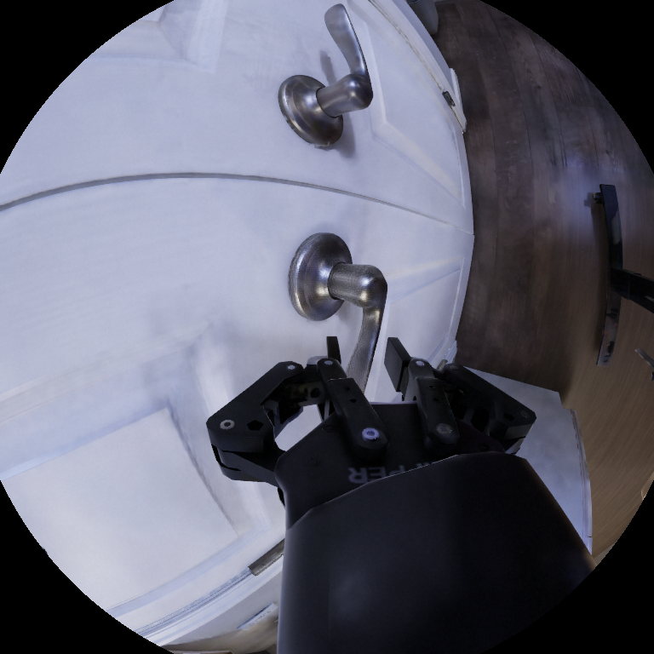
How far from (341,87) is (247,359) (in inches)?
7.48

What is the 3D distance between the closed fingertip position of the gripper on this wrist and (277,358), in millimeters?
60

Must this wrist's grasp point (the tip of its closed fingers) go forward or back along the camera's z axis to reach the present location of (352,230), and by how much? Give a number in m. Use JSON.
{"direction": "forward", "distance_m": 0.029}

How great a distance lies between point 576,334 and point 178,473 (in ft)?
3.966

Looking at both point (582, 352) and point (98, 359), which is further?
point (582, 352)

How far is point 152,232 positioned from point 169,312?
4.0cm

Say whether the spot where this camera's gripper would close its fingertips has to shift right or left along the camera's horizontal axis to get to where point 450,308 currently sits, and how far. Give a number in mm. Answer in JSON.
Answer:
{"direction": "right", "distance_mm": 353}

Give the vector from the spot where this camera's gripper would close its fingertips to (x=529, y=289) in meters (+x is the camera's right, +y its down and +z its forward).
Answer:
(0.770, -0.164, 0.570)

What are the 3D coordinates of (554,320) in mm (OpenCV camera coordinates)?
(904, -25, 694)

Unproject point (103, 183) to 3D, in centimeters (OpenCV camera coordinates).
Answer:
(-9.8, -6.3, 6.4)

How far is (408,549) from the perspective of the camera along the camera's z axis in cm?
2.5

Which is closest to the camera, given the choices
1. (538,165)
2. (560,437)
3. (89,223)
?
(89,223)

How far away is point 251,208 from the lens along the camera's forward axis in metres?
0.124

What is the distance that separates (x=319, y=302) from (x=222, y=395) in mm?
93

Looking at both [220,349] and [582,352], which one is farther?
[582,352]

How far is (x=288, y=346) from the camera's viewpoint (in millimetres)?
182

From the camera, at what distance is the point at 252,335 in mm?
152

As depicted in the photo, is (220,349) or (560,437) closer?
(220,349)

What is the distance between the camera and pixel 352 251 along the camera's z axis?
0.690 feet

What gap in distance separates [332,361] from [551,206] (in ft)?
3.493

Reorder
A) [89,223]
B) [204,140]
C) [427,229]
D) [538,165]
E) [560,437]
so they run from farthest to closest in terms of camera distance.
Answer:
[538,165] → [560,437] → [427,229] → [204,140] → [89,223]

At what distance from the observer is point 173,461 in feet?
0.406

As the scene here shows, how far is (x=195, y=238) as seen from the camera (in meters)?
0.105

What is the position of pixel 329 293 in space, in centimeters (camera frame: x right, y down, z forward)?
(0.2, -2.3, 17.0)

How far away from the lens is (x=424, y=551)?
0.077 feet

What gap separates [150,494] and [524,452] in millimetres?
850

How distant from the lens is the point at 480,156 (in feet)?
2.275
